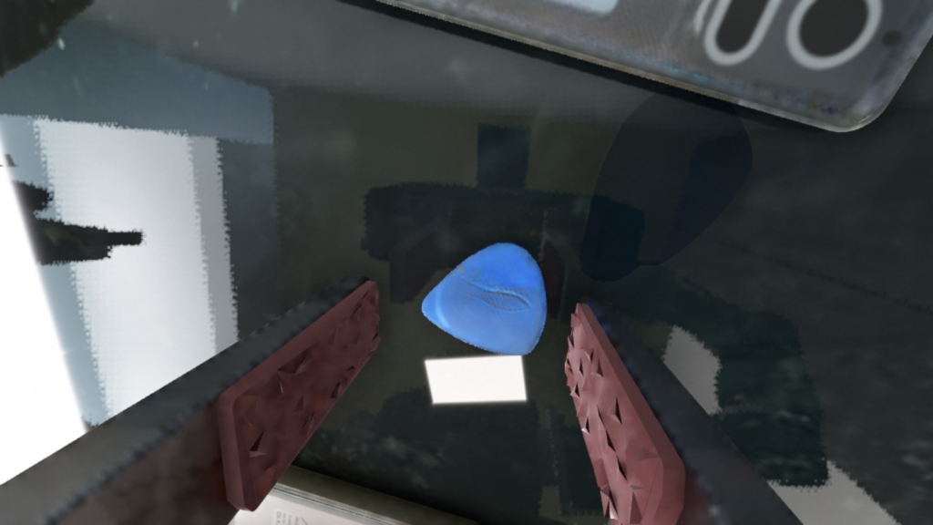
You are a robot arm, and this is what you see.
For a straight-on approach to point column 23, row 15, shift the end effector 11.6 cm to the left and 7.1 cm up.
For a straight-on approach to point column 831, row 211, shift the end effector 7.6 cm to the right and 2.5 cm up.
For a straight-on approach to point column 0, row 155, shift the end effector 13.9 cm to the left and 3.8 cm up.
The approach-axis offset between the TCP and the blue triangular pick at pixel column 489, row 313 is 1.0 cm.
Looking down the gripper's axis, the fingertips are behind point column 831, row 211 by 1.3 cm.
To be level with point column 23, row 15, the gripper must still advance 1.4 cm.
